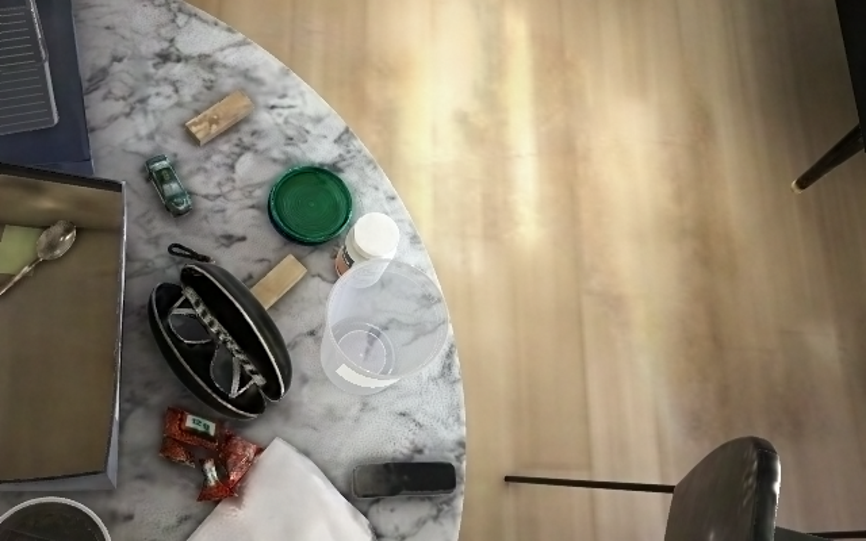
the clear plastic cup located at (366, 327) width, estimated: 11.6 cm
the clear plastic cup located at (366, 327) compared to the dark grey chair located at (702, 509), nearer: the clear plastic cup
